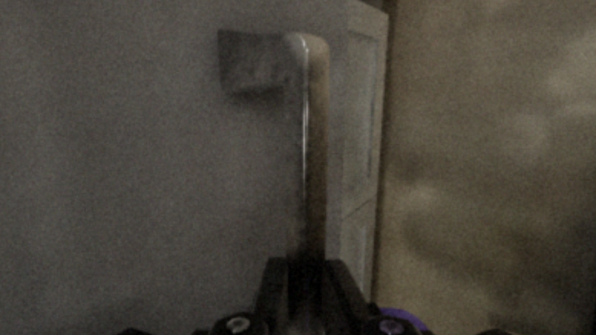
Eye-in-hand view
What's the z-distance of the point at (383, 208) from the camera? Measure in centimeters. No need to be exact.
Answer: I'd estimate 93 cm.
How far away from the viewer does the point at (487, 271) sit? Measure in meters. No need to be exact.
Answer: I'd estimate 0.80 m.
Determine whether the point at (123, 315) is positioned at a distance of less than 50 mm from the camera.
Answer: no
